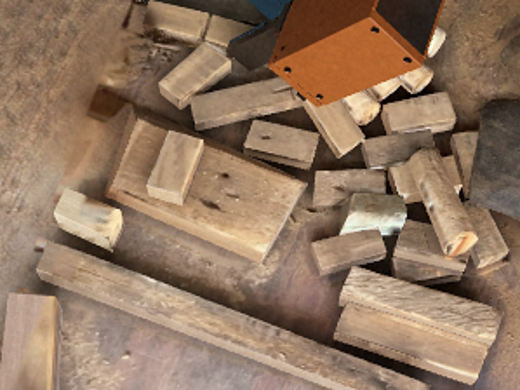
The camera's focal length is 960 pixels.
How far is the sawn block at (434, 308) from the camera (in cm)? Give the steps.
True size ≈ 9.8 cm
Edge pixels: (344, 285), (498, 325)
Size in the image = √((498 − 344)² + (325 − 285)²) = 159 px
Depth = focal length × true size / size in the image = 960 × 9.8 / 159 = 59.2 cm
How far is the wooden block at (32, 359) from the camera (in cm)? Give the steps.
True size ≈ 3.4 cm
Edge pixels: (2, 357), (58, 361)
Size in the image = √((58 − 2)² + (361 − 357)²) = 56 px
Depth = focal length × true size / size in the image = 960 × 3.4 / 56 = 58.3 cm
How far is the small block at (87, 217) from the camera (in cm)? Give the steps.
True size ≈ 4.5 cm
Edge pixels: (57, 204), (121, 233)
Size in the image = √((121 − 57)² + (233 − 204)²) = 70 px
Depth = focal length × true size / size in the image = 960 × 4.5 / 70 = 61.7 cm
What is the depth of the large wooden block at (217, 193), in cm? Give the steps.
True size ≈ 12.3 cm
Edge pixels: (118, 149), (284, 224)
Size in the image = √((284 − 118)² + (224 − 149)²) = 182 px
Depth = focal length × true size / size in the image = 960 × 12.3 / 182 = 64.9 cm
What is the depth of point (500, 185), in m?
0.636
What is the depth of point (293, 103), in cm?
66.4
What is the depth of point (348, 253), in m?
0.619
